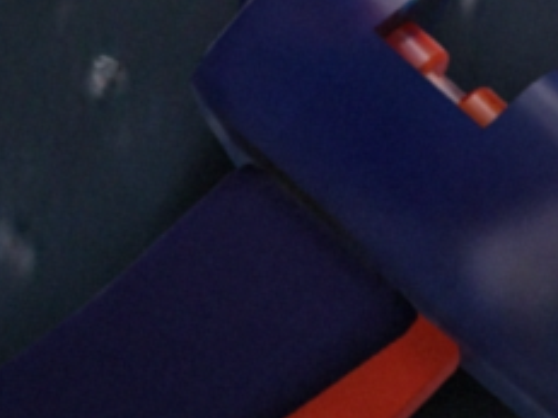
- how far is it the blue hot glue gun located at x=474, y=235 to the surface at x=64, y=129
- approx. 0.059 metres
- In this image, is the blue hot glue gun located at x=474, y=235 over 0.23 metres away from the camera? Return a boolean.
- true
- Judging from the image, how far is the surface at x=124, y=399 from the surface at x=109, y=312?
- approx. 0.010 metres
- How far back from the lens is the surface at x=124, y=399?
- approx. 0.317 metres
- How far off is the surface at x=80, y=291 from the surface at x=356, y=233?
- approx. 0.039 metres
- Is the separation between the surface at x=64, y=129 and the camera under 0.9 metres? Return a boolean.
- true
